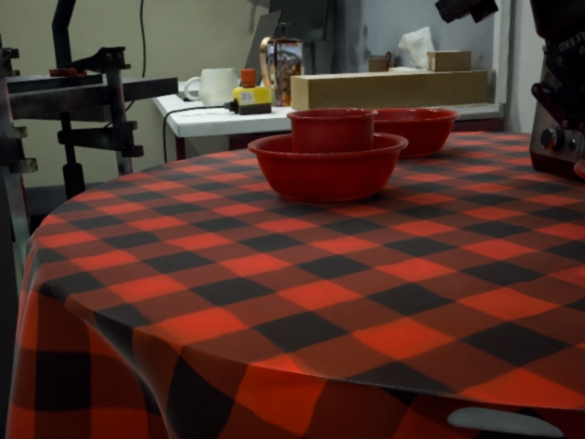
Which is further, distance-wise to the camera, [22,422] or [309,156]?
[309,156]

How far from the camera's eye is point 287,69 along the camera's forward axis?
1762mm

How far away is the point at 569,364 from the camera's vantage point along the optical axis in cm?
33.8

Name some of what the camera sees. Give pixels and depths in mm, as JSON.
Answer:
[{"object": "cream container", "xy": [223, 87], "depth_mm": 1850}, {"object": "emergency stop button", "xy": [246, 104], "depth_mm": 1601}, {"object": "red bowl", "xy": [282, 167], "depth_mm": 664}]

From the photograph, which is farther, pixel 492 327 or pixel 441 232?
pixel 441 232

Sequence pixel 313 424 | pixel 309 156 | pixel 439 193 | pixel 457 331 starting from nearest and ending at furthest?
pixel 313 424, pixel 457 331, pixel 309 156, pixel 439 193

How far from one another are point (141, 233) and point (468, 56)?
1246 mm

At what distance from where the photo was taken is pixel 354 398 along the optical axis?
33.8 centimetres

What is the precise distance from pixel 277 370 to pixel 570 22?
0.405 metres

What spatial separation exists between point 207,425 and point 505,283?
21.3 cm

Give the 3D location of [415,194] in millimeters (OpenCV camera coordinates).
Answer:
(126, -26, 716)

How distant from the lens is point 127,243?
22.57 inches

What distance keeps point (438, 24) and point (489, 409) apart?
68.53 inches

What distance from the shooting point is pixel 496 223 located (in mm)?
592

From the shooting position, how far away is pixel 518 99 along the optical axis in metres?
1.635

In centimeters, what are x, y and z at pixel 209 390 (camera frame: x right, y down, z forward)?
(-4.3, 8.8, 36.1)

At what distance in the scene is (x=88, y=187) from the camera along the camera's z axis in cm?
228.8

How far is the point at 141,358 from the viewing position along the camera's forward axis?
1.311 ft
